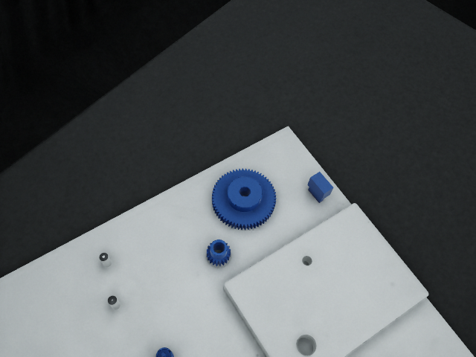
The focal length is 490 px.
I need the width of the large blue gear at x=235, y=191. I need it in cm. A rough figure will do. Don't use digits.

six centimetres

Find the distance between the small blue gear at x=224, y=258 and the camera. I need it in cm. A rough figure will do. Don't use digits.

forty-four centimetres

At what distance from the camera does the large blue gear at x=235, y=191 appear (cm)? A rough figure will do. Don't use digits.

forty-six centimetres

